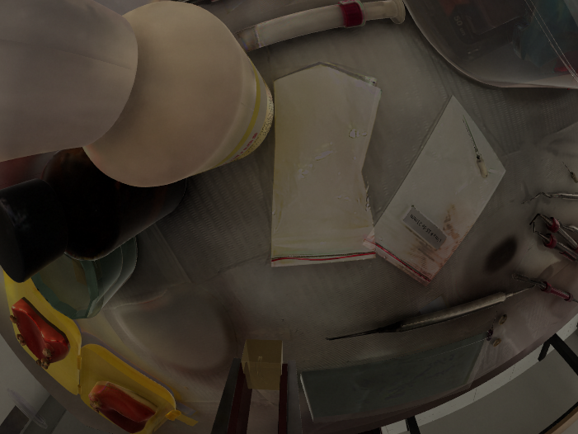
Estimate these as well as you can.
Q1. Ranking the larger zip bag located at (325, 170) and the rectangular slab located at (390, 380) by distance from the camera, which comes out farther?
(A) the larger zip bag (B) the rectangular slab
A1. B

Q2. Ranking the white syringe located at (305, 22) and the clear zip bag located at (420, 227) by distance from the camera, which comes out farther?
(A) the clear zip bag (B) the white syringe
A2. A

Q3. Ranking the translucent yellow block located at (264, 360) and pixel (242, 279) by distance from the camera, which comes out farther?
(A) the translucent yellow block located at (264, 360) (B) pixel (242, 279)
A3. B

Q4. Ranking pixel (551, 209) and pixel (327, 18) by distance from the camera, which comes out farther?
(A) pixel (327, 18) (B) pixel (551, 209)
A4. B

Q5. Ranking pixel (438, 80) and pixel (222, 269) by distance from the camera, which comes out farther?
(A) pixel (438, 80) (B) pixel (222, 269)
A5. B

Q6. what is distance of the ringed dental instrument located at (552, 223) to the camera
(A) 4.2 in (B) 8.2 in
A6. A

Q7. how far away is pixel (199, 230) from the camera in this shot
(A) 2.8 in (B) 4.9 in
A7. B

